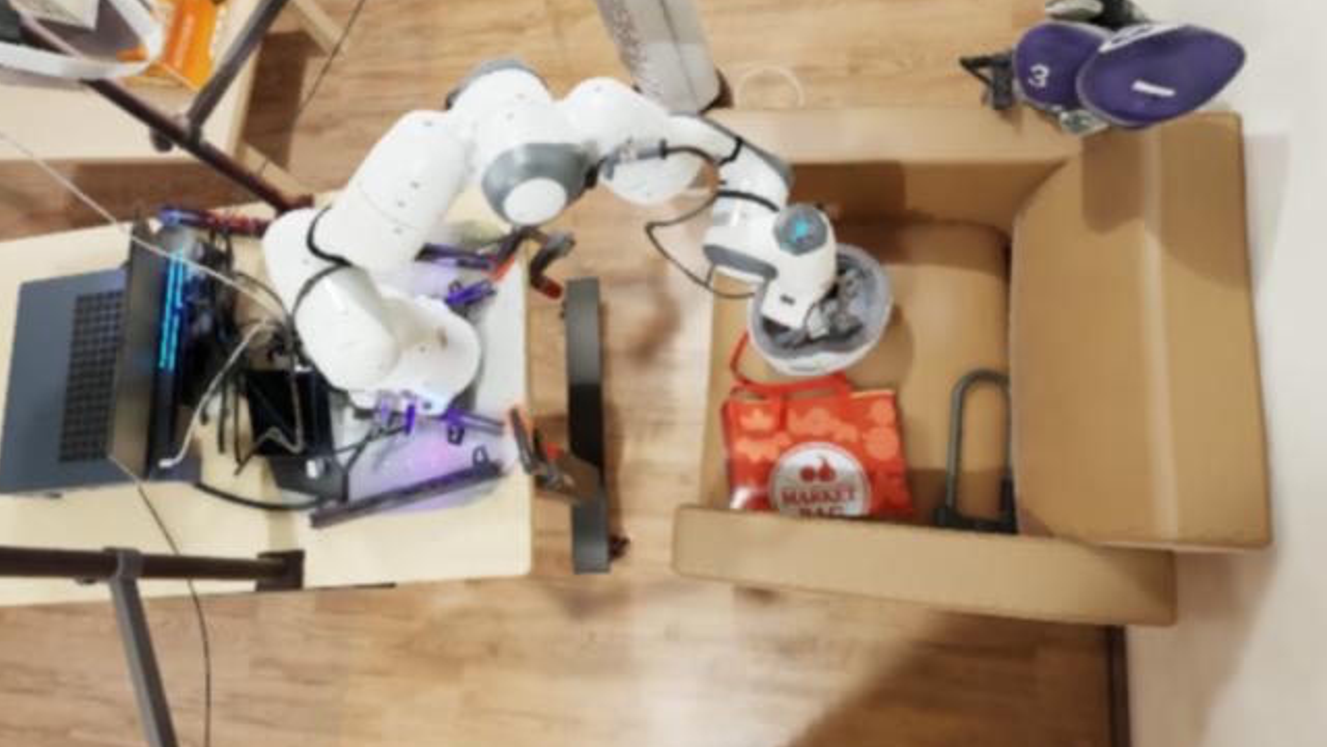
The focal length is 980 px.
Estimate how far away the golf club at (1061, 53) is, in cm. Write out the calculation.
Real span: about 10.6 cm
Opposite edges: (1037, 107), (1075, 23)
Span in pixels = sqrt((1075 - 1037)^2 + (107 - 23)^2) = 92 px
Distance = focal length * real span / span in pixels = 980 * 10.6 / 92 = 112.9 cm
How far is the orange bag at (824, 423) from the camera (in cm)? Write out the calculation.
Real span: about 29.0 cm
Opposite edges: (721, 423), (897, 423)
Span in pixels = 897 - 721 = 176 px
Distance = focal length * real span / span in pixels = 980 * 29.0 / 176 = 161.5 cm
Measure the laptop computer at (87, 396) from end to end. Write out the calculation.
Real span: about 36.6 cm
Opposite edges: (79, 489), (100, 269)
Span in pixels = sqrt((100 - 79)^2 + (489 - 269)^2) = 221 px
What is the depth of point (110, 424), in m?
1.30
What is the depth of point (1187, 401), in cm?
120.7
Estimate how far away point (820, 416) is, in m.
1.66
